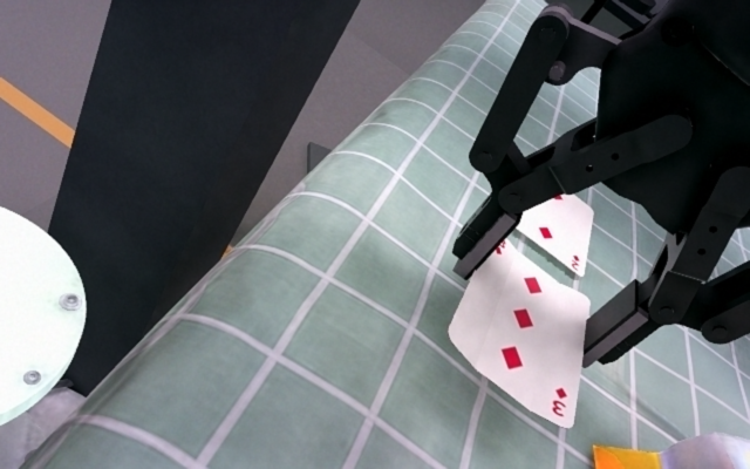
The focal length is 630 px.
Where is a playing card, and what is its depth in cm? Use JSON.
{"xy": [540, 368], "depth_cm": 23.8}
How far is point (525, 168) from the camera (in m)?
0.239
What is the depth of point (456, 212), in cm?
33.6
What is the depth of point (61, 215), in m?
0.644
